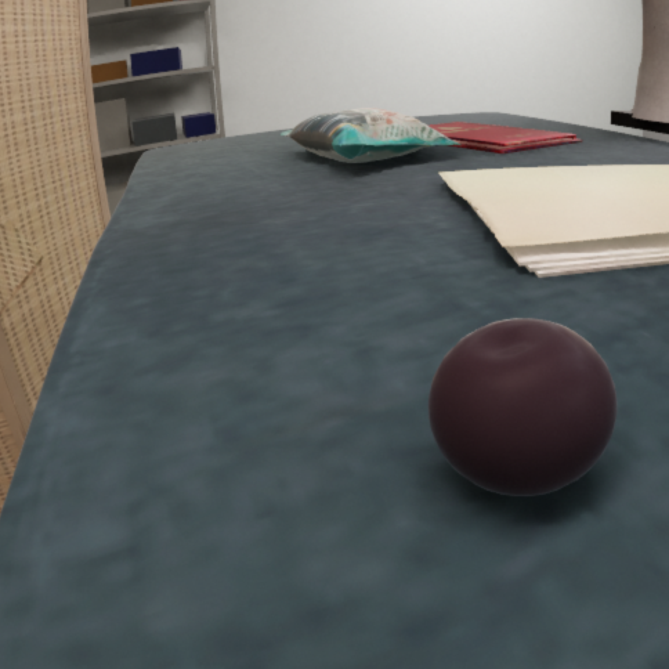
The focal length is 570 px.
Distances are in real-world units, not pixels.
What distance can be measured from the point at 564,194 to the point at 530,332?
28.4 centimetres

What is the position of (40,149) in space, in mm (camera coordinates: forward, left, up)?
(1080, 645, 375)

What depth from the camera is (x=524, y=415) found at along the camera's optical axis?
0.115m

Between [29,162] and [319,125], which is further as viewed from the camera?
[29,162]

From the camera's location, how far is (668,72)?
0.620m

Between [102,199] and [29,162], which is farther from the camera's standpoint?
[102,199]

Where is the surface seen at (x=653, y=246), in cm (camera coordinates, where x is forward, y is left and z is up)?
(27.3, -17.2, 4.6)

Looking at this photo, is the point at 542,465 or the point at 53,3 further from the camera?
the point at 53,3

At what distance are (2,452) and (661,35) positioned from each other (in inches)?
54.35

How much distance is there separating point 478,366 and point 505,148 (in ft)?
1.836

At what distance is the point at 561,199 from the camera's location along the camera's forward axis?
1.160 ft

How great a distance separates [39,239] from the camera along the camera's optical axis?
3.620ft

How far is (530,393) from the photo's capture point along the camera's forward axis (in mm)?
116

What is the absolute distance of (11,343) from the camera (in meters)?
1.024

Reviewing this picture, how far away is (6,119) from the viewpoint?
960mm

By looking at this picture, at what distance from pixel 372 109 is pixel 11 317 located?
2.713ft

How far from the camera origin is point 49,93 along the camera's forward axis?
1.080 metres

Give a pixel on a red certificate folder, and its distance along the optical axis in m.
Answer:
(519, 141), 0.610 m
